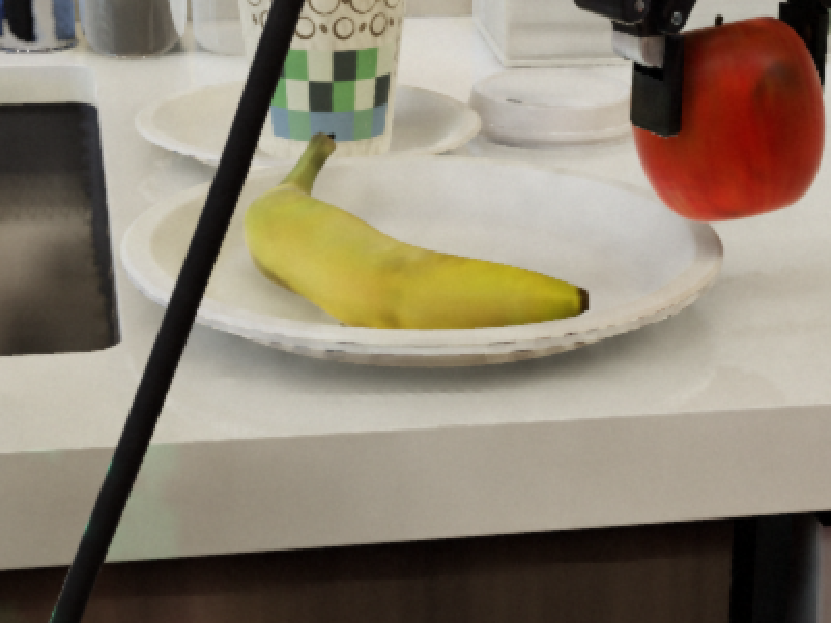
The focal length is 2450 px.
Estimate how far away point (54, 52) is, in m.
1.25
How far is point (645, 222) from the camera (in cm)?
97.8
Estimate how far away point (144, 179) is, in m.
1.05
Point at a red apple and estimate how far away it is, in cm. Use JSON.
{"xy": [763, 166], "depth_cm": 89.3}
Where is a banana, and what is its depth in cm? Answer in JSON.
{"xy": [363, 280], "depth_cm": 86.5}
